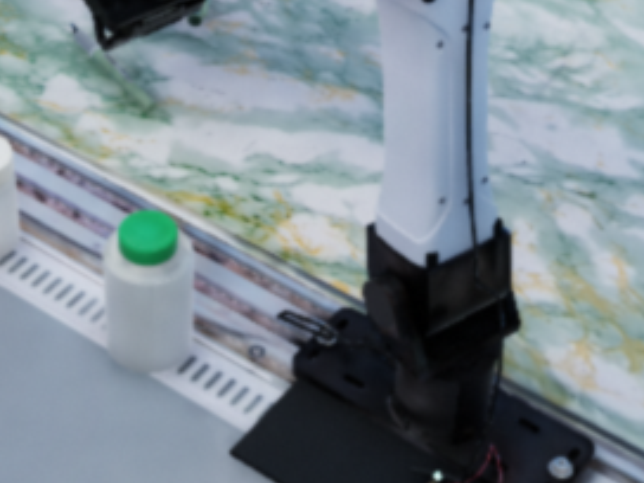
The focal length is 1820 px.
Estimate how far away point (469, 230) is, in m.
1.10
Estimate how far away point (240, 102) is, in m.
1.45
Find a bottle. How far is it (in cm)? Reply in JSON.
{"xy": [131, 311], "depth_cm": 119.3}
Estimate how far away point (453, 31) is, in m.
1.02
